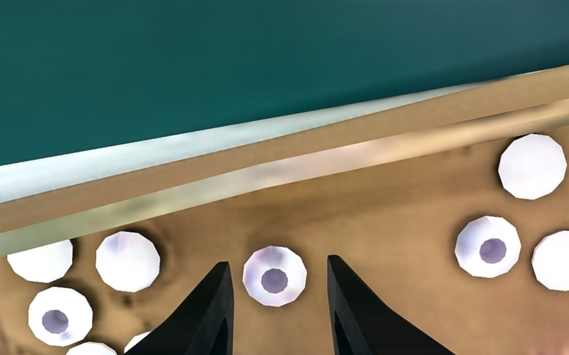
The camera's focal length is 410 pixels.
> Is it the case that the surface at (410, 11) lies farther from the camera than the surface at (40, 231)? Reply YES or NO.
YES
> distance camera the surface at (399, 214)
12.5cm
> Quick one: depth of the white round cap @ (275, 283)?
12.6cm
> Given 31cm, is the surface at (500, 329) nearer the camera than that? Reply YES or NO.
YES
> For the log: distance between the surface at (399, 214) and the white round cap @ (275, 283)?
4.3cm
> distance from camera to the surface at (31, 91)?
12.8cm
